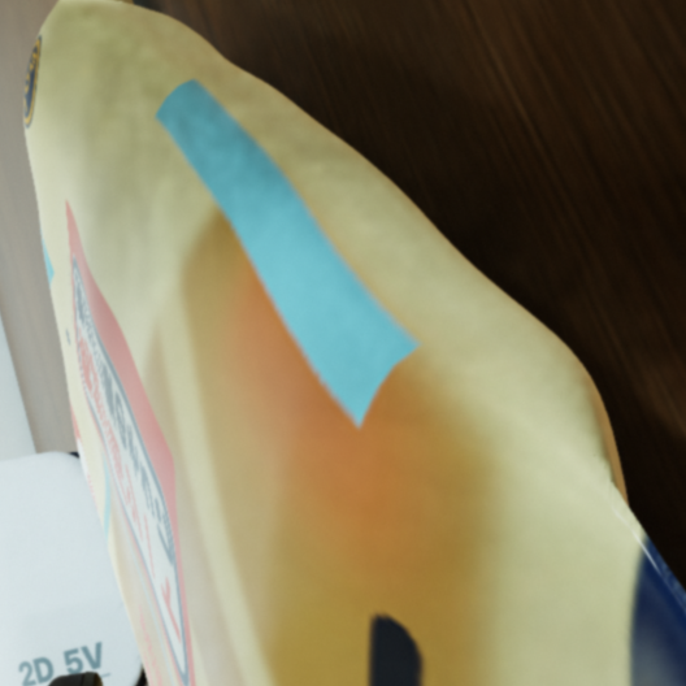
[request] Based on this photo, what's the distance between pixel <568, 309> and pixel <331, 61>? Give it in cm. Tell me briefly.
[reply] Just about 5.6 cm.
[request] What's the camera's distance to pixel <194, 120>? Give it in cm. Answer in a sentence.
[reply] The depth is 11.1 cm.
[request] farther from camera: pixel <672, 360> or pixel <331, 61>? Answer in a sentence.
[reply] Pixel <331, 61> is further.
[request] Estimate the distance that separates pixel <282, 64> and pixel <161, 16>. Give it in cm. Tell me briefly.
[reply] 1.9 cm or so.
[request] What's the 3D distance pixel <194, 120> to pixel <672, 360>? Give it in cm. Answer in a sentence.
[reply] My estimate is 5.1 cm.
